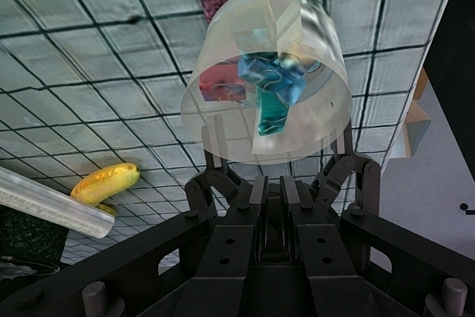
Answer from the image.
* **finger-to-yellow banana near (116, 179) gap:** 25 centimeters
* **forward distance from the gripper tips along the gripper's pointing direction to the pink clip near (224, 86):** 4 centimeters
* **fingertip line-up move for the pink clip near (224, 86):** left 3 centimeters and up 5 centimeters
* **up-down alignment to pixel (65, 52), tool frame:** up 8 centimeters
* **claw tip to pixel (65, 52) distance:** 19 centimeters
